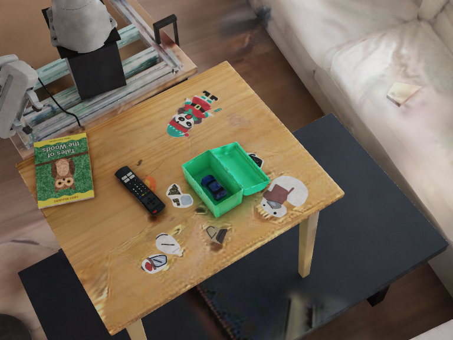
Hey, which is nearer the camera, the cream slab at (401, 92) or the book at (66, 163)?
the book
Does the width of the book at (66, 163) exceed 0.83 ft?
nope
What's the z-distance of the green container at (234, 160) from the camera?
5.0 ft
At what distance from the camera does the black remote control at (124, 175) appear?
4.9 ft
